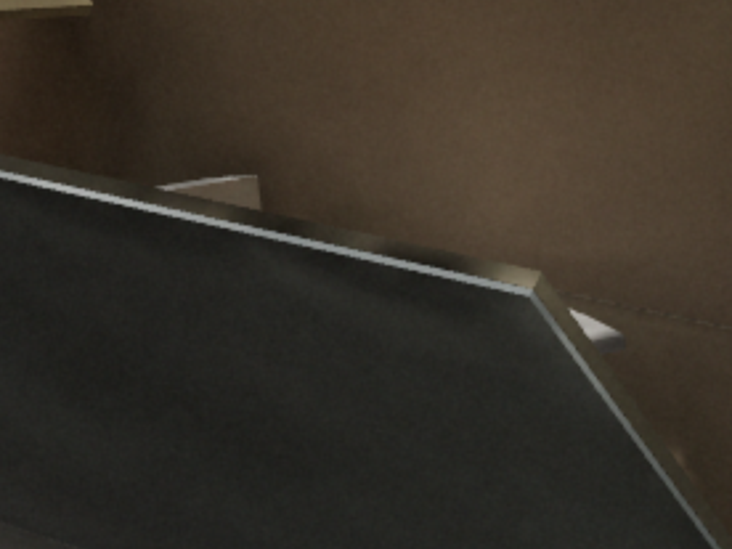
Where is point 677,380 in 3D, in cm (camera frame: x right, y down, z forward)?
(6.8, 2.3, 54.8)

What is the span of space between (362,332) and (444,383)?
11 mm

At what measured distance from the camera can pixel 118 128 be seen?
0.642 m

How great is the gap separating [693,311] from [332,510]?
0.215 metres

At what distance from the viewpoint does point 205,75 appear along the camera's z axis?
24.23 inches

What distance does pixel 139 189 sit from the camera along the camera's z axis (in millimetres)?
278

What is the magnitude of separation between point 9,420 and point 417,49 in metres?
0.208

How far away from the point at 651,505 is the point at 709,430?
0.893 ft

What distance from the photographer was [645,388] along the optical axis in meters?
0.555

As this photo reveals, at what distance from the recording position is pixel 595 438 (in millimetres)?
268

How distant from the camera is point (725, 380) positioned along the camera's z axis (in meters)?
0.540

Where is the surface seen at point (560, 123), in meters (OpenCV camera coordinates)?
(0.042, -0.033, 0.549)

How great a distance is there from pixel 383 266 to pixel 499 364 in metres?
0.018

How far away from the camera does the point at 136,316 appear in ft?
1.018

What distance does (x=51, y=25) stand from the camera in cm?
64.6

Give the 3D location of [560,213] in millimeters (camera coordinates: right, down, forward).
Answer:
(43, -13, 557)

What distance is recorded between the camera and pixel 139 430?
35.5 cm
